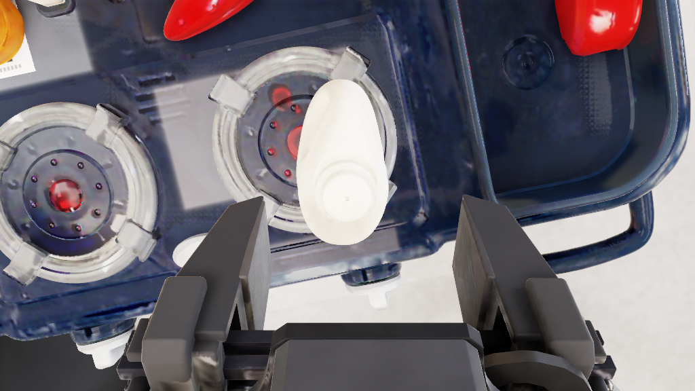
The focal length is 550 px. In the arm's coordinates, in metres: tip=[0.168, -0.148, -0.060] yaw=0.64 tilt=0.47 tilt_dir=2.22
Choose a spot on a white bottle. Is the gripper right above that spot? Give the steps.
White bottle: pixel (339, 119)
Where the gripper would land: (361, 225)
Gap right in the picture ≈ -0.006 m
Gap up in the picture ≈ 0.031 m
Picture right, in the arm's axes = (cos(yaw), sin(yaw)) = (cos(0.64), sin(0.64)) = (0.802, 0.597)
Picture up, in the arm's axes = (-sin(yaw), cos(yaw)) = (-0.597, 0.802)
Move = gap right · picture right + gap up · picture up = -0.006 · (0.802, 0.597) + 0.031 · (-0.597, 0.802) = (-0.023, 0.021) m
New position = tip + move = (0.168, -0.148) + (-0.023, 0.021) = (0.145, -0.127) m
Length of the move = √((-0.023)² + 0.021²) = 0.031 m
Lined up (within 0.02 m)? 0.031 ≥ 0.02, so no
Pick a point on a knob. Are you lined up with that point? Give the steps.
Knob: pixel (375, 288)
Where the gripper would land: (361, 225)
Gap right in the picture ≈ 0.009 m
Gap up in the picture ≈ -0.049 m
Picture right, in the arm's axes = (cos(yaw), sin(yaw)) = (cos(0.64), sin(0.64)) = (0.802, 0.597)
Picture up, in the arm's axes = (-sin(yaw), cos(yaw)) = (-0.597, 0.802)
Move = gap right · picture right + gap up · picture up = 0.009 · (0.802, 0.597) + (-0.049) · (-0.597, 0.802) = (0.036, -0.034) m
New position = tip + move = (0.168, -0.148) + (0.036, -0.034) = (0.204, -0.182) m
Length of the move = √(0.036² + (-0.034)²) = 0.050 m
Lined up (within 0.02 m)? 0.050 ≥ 0.02, so no
